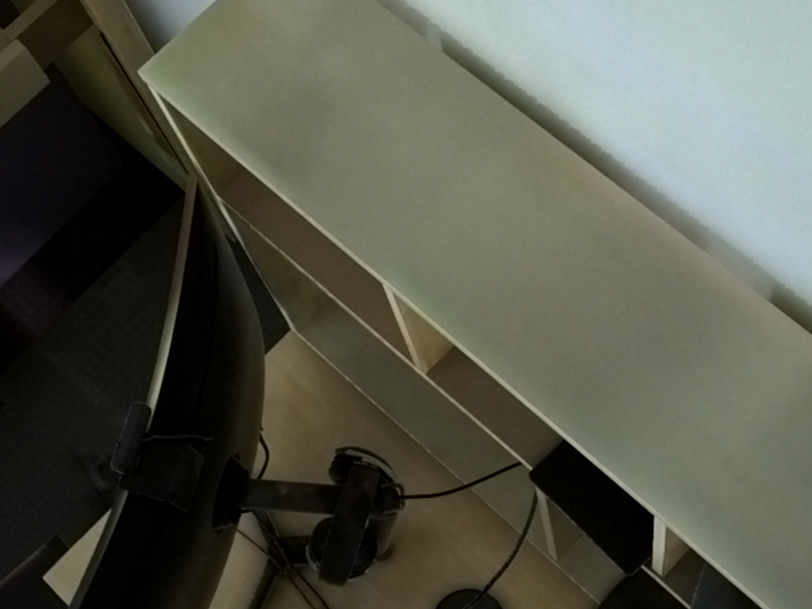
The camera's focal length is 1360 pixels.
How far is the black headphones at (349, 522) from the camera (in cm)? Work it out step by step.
Actual span ≈ 20.0 cm
Opposite edges: (331, 585), (370, 451)
Span in pixels = √((370 - 331)² + (585 - 451)²) = 140 px
Distance from the camera = focal length · actual span / span in pixels = 1360 · 20.0 / 140 = 194.3 cm
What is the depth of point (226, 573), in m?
2.193
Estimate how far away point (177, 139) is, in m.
2.813
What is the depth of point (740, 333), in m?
1.416
